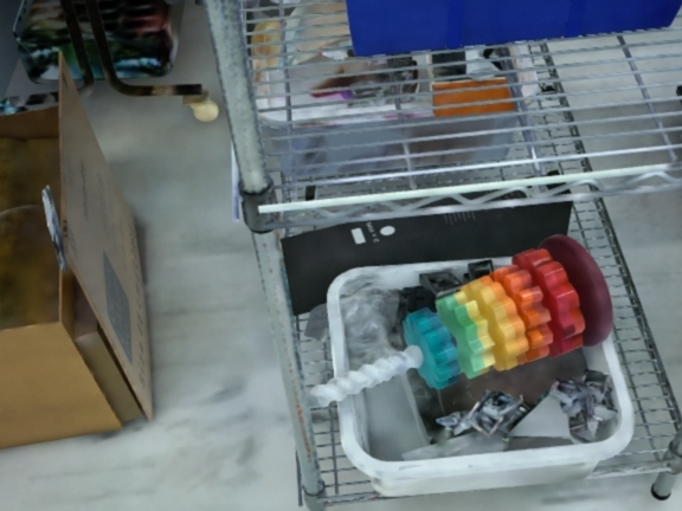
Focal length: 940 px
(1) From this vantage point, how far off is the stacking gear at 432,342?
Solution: Roughly 3.7 ft.
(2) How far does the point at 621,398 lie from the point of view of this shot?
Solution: Roughly 3.8 ft.
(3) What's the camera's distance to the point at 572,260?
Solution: Roughly 3.9 ft.
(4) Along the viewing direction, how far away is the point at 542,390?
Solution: Roughly 4.1 ft.
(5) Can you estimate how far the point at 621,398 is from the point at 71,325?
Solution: Roughly 2.4 ft.
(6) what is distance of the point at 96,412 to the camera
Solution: Roughly 4.7 ft.
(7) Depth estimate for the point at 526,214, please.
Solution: Roughly 4.7 ft.
